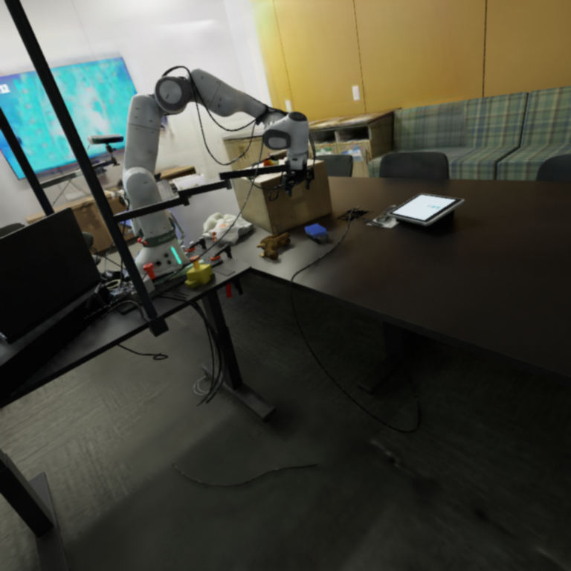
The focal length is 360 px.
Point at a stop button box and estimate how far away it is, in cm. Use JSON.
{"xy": [197, 279], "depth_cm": 132.8}
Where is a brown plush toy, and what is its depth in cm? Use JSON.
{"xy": [270, 241], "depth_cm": 156.7}
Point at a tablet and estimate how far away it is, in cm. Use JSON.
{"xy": [440, 207], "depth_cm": 144.0}
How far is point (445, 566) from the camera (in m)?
1.086
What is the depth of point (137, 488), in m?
1.553
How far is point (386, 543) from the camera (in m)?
1.174
